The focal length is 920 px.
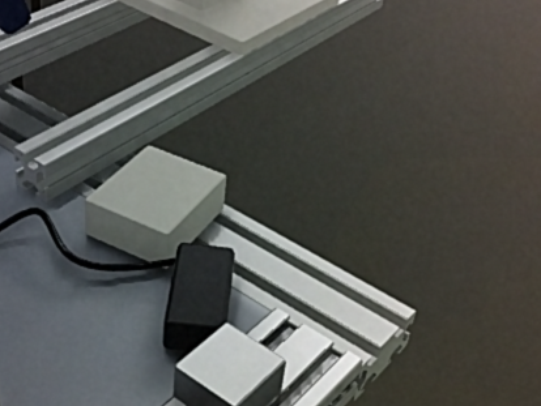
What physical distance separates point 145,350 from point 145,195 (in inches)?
4.14

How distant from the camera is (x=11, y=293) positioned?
0.519 m

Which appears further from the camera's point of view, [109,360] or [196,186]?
[196,186]

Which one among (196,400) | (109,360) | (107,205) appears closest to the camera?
(196,400)

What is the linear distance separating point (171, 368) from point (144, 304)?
0.051m

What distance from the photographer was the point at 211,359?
0.459 meters

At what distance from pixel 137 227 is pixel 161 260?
0.024 metres

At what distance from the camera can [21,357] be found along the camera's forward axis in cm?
48.3

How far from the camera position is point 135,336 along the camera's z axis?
50.4 centimetres

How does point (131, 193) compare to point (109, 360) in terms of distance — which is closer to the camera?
point (109, 360)

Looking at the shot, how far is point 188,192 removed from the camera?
56.4 centimetres

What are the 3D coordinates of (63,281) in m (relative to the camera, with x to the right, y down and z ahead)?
(-0.121, 0.046, 0.532)

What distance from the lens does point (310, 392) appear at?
479 millimetres

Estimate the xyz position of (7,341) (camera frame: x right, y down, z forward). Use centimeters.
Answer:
(-14.2, 7.5, 49.0)

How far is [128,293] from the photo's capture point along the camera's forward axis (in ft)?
1.738

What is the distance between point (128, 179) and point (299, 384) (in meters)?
0.170

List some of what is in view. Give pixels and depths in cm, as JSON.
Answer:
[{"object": "small white box", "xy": [144, 222], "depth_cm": 53.7}]

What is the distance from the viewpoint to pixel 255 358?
0.463 meters
